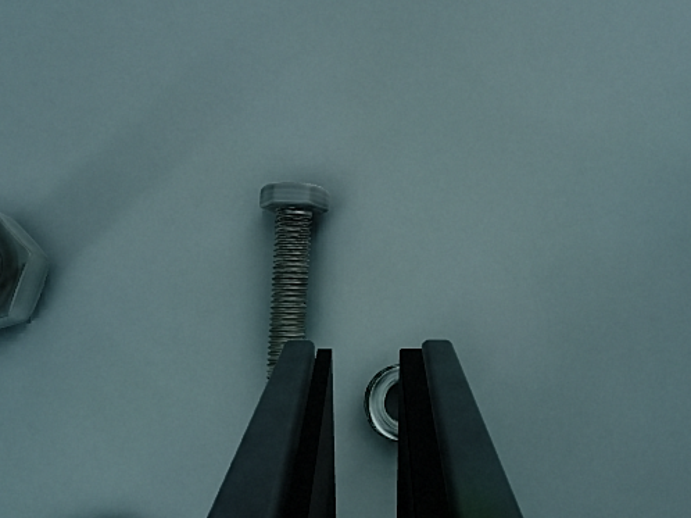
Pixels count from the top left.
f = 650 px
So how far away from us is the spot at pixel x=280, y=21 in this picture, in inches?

Close to 7.6 inches.

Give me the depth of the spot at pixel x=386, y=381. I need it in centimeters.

I'd estimate 16.4 centimeters.

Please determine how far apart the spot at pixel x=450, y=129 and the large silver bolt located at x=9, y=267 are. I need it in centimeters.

12.3 centimeters

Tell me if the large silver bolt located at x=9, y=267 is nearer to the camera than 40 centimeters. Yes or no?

yes

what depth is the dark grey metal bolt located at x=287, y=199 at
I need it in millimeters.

166 millimeters from the camera.

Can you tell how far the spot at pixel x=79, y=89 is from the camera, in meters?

Maybe 0.192 meters.

